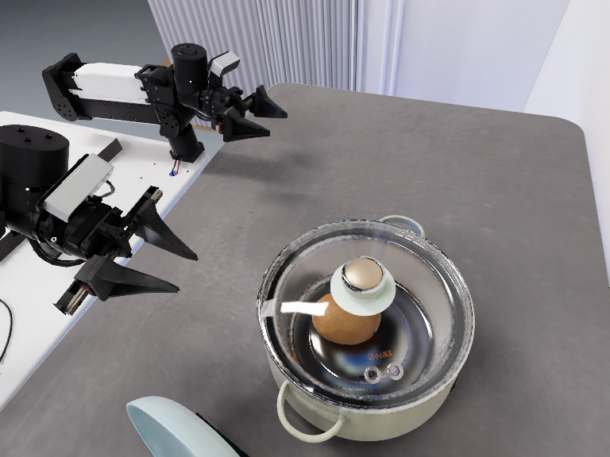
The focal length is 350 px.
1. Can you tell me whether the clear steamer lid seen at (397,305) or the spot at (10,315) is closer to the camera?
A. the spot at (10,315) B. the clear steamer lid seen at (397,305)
B.
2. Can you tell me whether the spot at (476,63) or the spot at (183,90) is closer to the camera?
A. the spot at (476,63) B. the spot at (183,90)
B.
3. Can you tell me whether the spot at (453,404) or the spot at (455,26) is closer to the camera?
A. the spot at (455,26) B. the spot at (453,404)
B.
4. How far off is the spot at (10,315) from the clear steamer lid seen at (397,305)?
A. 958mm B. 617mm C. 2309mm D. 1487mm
B.
